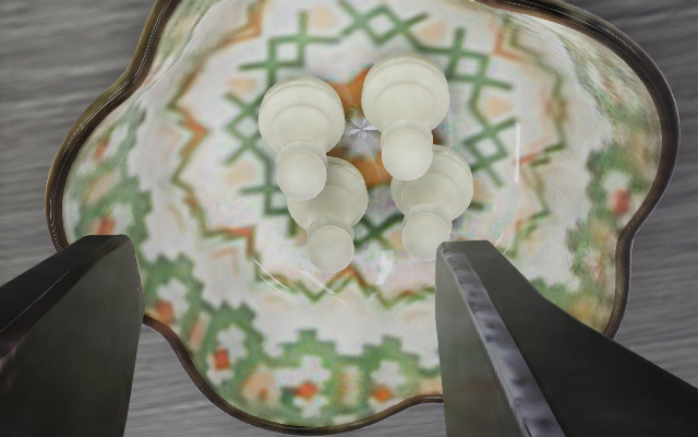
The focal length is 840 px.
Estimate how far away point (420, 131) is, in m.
0.14
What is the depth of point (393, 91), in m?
0.15
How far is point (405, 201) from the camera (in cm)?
16.1
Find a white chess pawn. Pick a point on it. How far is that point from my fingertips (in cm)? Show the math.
Where the fingertips would meet: at (290, 340), depth ≈ 11.8 cm
White chess pawn: at (402, 121), depth ≈ 14.0 cm
Forward = object depth - fingertip depth = 14.0 - 11.8 = 2.2 cm
Right of the fingertips ≈ 1.7 cm
Down from the fingertips ≈ -3.3 cm
Distance = √(forward² + right² + down²) = √(2.2² + 1.7² + (-3.3)²) = 4.3 cm
